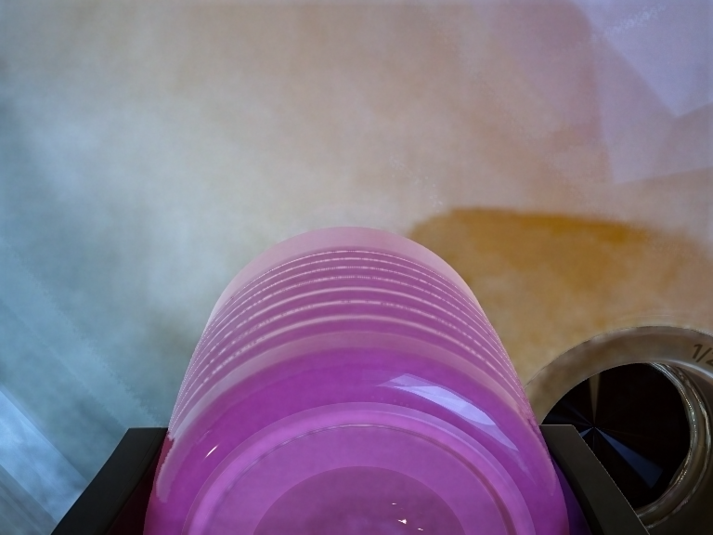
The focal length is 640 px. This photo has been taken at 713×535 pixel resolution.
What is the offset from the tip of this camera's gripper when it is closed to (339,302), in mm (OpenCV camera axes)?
(-2, -29, -14)

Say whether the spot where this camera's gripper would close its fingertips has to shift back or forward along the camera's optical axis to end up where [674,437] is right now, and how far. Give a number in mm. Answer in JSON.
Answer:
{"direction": "forward", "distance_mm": 169}

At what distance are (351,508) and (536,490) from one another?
0.077ft

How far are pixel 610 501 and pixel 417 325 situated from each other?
1.34 inches

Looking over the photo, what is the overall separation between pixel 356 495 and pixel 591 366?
175mm

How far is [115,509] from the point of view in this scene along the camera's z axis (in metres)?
0.08

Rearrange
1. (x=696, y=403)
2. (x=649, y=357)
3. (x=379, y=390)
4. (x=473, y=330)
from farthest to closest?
(x=696, y=403)
(x=649, y=357)
(x=473, y=330)
(x=379, y=390)

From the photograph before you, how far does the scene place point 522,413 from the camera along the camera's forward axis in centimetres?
8.6

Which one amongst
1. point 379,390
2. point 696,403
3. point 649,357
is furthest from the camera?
point 696,403

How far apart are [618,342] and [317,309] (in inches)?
6.65

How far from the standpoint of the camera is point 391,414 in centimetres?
7.7

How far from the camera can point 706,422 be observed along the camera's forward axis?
0.27m

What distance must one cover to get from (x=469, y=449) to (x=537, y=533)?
0.049 feet

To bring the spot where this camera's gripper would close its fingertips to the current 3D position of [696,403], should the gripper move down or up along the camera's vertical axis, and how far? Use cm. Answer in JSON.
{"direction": "down", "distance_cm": 2.4}

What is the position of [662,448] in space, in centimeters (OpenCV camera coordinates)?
(13.6, 8.1, 28.4)

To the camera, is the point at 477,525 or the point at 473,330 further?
the point at 473,330

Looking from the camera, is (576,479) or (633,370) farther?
(633,370)

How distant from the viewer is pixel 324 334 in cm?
8.7

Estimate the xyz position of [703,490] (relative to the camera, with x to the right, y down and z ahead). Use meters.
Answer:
(0.145, 0.094, 0.267)

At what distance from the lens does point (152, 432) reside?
0.334 ft

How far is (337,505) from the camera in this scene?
8.0cm

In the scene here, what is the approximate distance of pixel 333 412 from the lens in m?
0.08

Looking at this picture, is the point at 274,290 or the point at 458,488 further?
the point at 274,290

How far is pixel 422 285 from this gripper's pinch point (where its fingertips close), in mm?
34

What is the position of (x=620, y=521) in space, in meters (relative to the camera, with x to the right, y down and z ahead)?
(0.033, 0.031, 0.079)

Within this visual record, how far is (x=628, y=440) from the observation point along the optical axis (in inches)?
11.29

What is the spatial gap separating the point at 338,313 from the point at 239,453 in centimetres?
2.6
